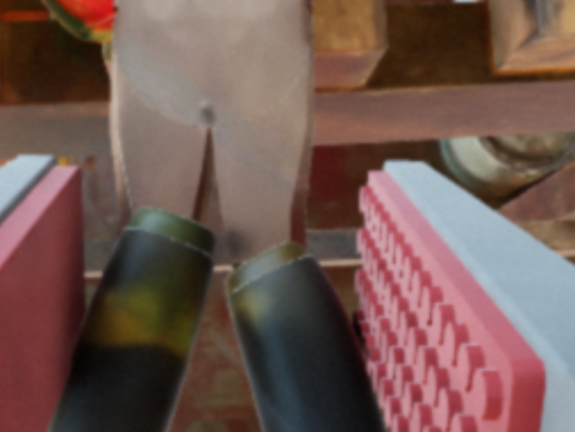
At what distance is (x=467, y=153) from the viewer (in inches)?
34.80

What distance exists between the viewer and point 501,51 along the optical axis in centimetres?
19.7

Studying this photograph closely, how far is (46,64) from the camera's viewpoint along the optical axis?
0.637ft

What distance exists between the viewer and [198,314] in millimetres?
103

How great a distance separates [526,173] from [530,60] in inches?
26.51

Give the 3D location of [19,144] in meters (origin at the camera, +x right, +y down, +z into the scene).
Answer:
(-0.069, -0.018, 0.226)

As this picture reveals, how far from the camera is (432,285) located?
0.073 metres

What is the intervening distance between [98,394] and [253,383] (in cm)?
1.7

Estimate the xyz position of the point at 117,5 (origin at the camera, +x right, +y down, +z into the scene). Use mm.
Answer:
(-21, -25, 107)

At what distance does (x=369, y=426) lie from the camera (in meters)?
0.096

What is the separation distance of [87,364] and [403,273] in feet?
0.125

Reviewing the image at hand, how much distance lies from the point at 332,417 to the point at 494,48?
128 millimetres

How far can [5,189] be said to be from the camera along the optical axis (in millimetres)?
87

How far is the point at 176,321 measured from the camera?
99mm

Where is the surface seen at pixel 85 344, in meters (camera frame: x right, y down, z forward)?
(-0.023, 0.014, 0.098)

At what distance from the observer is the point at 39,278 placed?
0.265 feet
